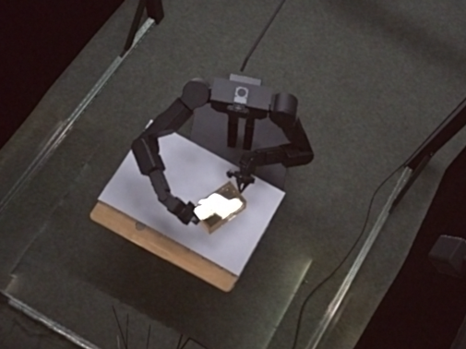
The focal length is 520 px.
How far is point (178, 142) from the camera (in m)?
2.739
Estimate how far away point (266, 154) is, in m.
2.564
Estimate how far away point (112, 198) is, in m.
2.631
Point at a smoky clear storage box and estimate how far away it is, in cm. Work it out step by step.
Location: (228, 195)
Edges: (210, 194), (229, 220)
Apparent size = √((229 − 210)² + (220 − 194)²) = 32 px
True size ≈ 16.4 cm
Depth = focal length × true size / apparent size = 520 × 16.4 / 32 = 266.5 cm
